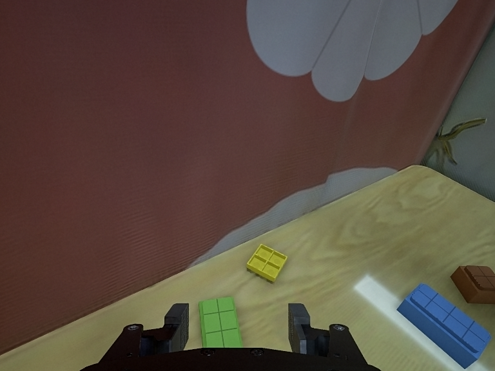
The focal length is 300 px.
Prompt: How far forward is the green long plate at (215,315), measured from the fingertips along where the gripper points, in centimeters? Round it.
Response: 10 cm.

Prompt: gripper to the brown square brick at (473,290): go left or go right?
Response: Right.

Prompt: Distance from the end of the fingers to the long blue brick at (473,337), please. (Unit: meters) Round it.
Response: 0.22 m.

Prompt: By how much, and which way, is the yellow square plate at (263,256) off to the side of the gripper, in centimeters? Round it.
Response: 2 cm right.

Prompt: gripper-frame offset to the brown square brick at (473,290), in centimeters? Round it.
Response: 23 cm right / 3 cm down / 14 cm forward.

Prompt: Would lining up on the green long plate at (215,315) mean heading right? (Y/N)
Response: N.

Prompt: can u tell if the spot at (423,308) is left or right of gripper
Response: Right.

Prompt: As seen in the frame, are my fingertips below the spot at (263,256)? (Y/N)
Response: Y.

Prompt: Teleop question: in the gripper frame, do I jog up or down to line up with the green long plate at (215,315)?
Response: Down.

